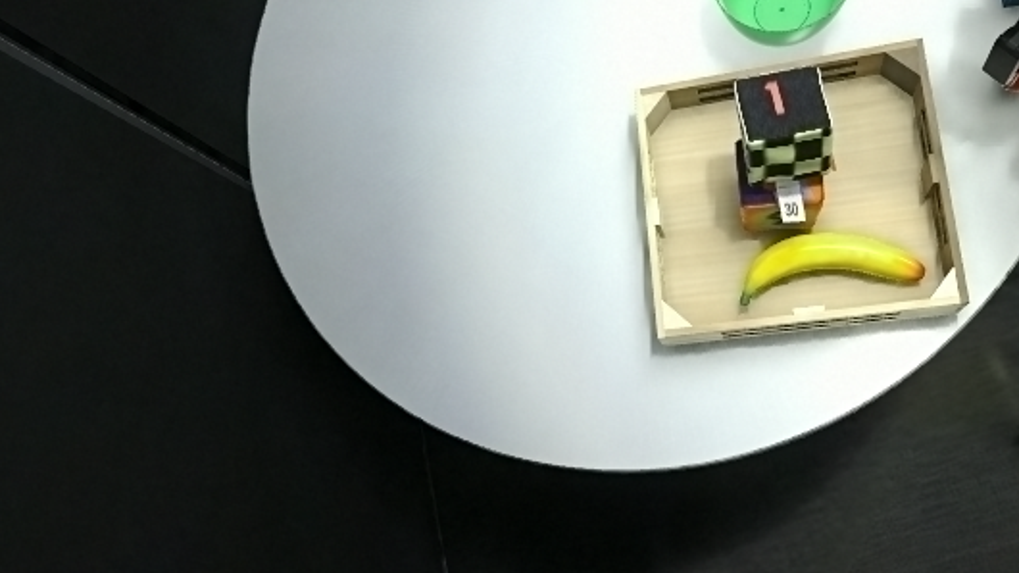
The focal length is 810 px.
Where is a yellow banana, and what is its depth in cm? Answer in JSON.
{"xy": [893, 266], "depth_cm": 81.1}
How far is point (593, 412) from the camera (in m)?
0.888
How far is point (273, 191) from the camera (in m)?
1.038
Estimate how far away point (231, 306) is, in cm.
116.3
